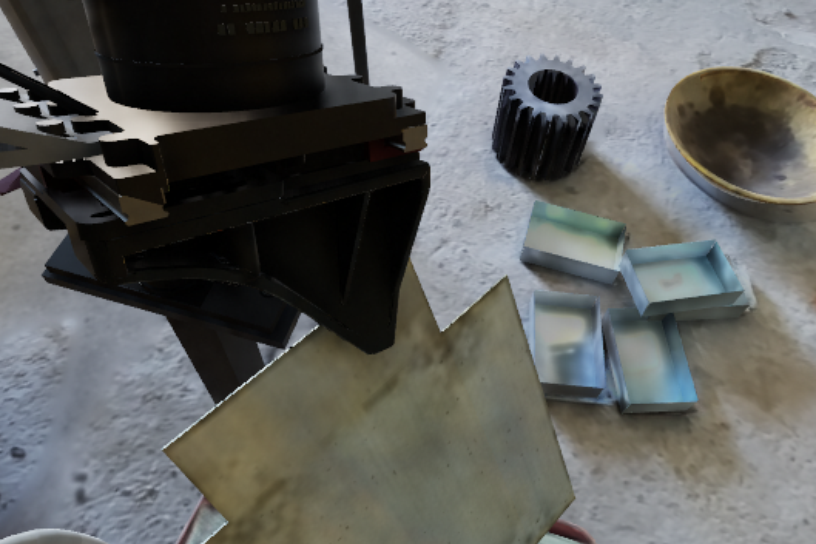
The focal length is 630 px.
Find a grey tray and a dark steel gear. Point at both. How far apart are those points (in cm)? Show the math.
Grey tray: pixel (677, 278), depth ≈ 120.6 cm
Dark steel gear: pixel (528, 107), depth ≈ 123.6 cm
Gap across the image ≈ 44.0 cm
Depth gap = 123.6 - 120.6 = 3.0 cm
Distance = √(gap across the image² + depth gap²) = √(44.0² + 3.0²) = 44.1 cm
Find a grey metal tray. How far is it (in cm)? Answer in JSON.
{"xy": [563, 248], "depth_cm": 127.2}
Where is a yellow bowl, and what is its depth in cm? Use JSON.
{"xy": [750, 119], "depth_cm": 147.7}
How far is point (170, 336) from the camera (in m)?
1.096
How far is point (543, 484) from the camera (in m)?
0.387
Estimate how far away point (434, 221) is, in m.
1.277
